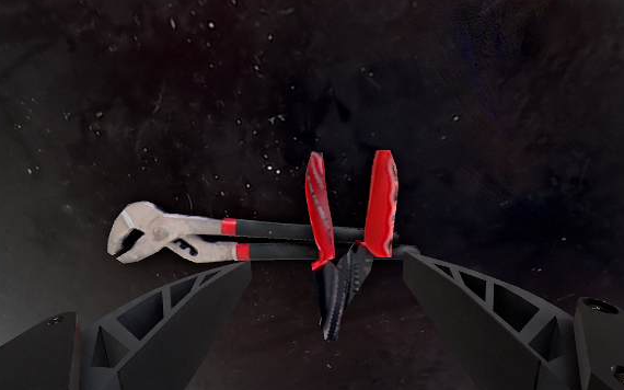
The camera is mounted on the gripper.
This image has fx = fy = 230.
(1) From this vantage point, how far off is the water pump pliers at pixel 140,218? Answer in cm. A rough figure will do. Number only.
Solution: 19
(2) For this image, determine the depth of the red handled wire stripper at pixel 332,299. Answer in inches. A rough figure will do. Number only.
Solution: 7
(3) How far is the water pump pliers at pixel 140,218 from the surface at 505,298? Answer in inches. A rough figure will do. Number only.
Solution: 9
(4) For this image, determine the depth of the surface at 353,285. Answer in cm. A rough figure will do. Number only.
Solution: 17
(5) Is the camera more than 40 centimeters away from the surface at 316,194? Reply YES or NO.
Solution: NO
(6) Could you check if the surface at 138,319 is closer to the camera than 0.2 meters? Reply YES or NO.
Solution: YES
